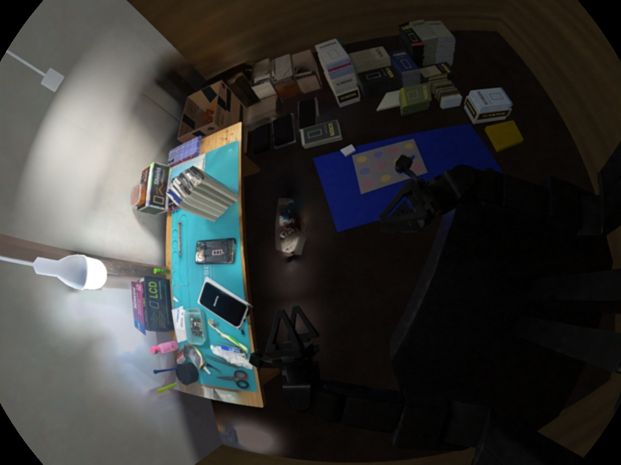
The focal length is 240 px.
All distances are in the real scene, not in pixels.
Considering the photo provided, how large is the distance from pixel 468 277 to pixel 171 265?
88.2 centimetres

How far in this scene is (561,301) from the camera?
0.281m

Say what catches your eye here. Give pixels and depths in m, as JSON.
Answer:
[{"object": "dark green screen box", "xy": [312, 135], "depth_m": 0.931}, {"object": "screen packet", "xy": [203, 175], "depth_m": 0.555}, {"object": "black packet", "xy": [370, 75], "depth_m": 0.853}, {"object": "teal work mat", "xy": [191, 281], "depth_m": 0.701}]

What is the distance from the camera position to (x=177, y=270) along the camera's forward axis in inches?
28.73

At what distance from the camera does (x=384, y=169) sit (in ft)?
2.767

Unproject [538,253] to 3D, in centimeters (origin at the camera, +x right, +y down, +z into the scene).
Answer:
(57.2, 5.4, 42.1)

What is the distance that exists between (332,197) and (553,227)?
2.329ft

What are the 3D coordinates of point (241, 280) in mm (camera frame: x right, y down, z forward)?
(-190, 133, 647)

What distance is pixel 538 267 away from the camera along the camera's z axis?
16.33 inches

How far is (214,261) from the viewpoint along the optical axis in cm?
67.7

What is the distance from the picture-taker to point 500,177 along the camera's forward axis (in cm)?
36.2

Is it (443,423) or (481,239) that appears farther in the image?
(481,239)

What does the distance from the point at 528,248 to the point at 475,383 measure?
13.95 inches

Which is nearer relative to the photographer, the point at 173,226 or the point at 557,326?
the point at 557,326

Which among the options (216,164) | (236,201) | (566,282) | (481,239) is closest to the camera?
(566,282)

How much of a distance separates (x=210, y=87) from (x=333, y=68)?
56.0 cm

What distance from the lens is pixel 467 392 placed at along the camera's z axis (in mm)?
334

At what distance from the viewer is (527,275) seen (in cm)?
42.3
